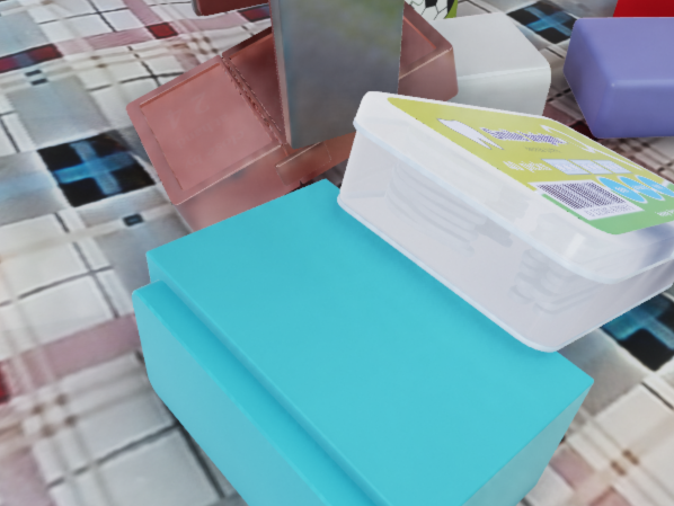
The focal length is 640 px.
Going straight from the clear floss pick box at pixel (570, 249) to point (102, 80) covers 15.9cm.
The depth of point (663, 58) is 18.3cm.
Point (416, 79) is more remote from the camera than the teal block at pixel (426, 428) by 6.8cm.
The camera is separated from the clear floss pick box at pixel (570, 249) by 8.6cm.
Comparing point (53, 311) with point (463, 62), the nearer to the camera is point (53, 311).
In this image, the depth of point (102, 80) is roughly 19.8cm.
